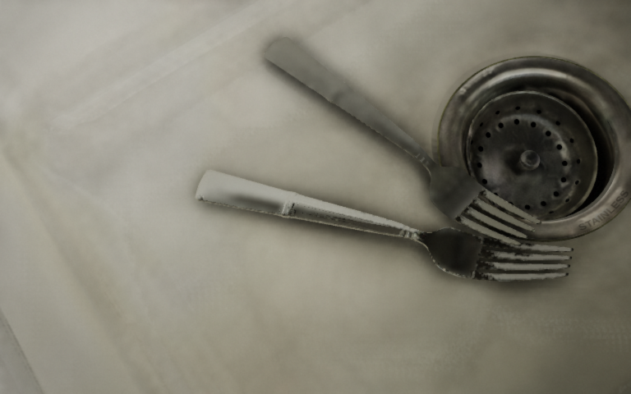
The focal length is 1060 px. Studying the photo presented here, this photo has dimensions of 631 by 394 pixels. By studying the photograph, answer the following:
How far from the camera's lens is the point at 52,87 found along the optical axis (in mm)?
588

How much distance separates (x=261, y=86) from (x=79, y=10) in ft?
0.375

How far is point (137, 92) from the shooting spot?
0.608 meters

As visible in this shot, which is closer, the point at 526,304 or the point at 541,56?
the point at 526,304

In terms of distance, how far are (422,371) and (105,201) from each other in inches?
7.82

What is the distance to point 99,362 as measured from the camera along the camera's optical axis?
1.539 ft

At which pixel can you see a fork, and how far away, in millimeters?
[451, 199], 583 millimeters

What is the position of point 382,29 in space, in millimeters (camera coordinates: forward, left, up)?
(628, -40, 99)

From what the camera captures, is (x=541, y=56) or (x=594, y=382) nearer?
(x=594, y=382)

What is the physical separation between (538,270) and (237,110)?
0.193 meters

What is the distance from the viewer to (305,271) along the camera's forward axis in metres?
0.568

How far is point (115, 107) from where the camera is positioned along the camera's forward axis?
606 millimetres

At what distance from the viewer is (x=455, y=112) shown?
605 mm

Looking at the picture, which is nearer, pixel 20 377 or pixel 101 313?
pixel 20 377

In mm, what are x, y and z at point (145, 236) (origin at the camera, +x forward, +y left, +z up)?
(581, 93, -22)

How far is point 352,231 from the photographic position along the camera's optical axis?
1.894ft

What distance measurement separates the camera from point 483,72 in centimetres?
61.4

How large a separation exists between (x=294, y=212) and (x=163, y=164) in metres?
0.083
